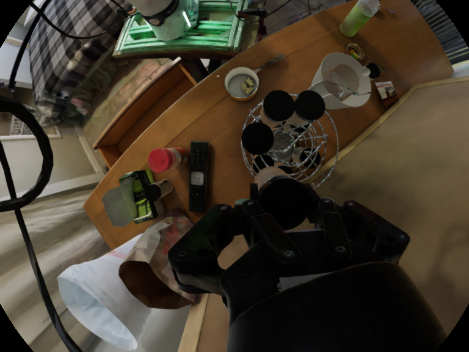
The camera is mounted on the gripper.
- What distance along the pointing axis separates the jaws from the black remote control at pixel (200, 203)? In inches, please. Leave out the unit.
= 10.5
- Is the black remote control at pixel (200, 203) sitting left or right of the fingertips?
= left
